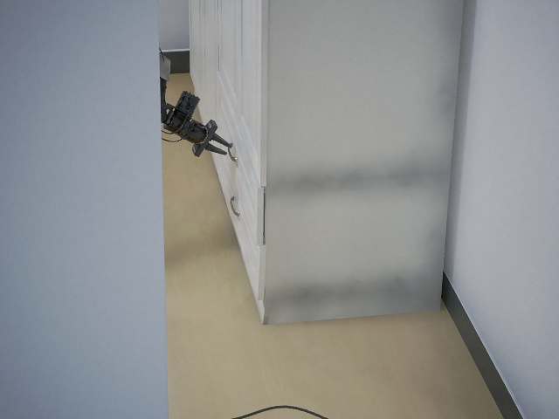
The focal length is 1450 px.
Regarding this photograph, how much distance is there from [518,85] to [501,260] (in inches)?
19.07

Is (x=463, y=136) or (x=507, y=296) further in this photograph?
(x=463, y=136)

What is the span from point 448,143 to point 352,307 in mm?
565

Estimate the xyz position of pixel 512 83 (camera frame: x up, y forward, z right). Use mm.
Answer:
(308, 3540, 568)

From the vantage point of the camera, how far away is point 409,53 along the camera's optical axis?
380.7cm

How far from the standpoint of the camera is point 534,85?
11.118 feet

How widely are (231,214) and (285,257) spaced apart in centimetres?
52.0

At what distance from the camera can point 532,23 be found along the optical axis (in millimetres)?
3370

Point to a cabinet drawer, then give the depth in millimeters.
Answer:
(248, 196), 4131 millimeters

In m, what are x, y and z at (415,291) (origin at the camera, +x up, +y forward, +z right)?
(-0.235, 4.176, 0.391)

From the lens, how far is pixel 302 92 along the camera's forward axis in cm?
380.6

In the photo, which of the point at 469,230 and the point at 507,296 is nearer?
the point at 507,296

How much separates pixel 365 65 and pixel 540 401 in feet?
3.21

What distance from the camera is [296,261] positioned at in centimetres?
405.6

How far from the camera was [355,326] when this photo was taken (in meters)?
4.14

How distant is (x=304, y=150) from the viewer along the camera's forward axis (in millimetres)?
3890

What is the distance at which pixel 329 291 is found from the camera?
412.5 cm

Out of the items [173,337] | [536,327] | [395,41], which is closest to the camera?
[536,327]
